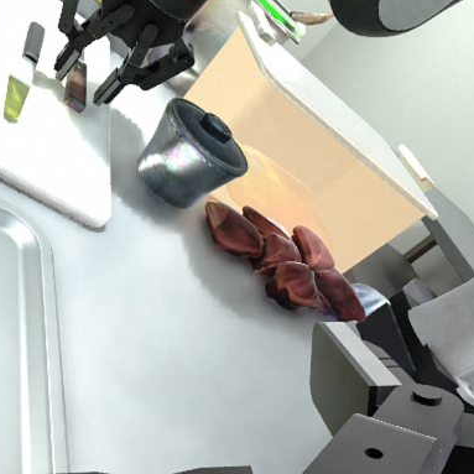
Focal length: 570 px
Input: Could you work out the full three-part move from my fingertips to the dark lidded container at [178, 173] in inches? No need to be exact. Answer in JSON. Positive means right and down and forward.
Output: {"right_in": 1, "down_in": 0, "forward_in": 16}
Input: Give the distance from the end effector fingertips to the surface at [192, 170]. In inches, please. No need to be exact. Answer in JSON.
Output: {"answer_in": 16}
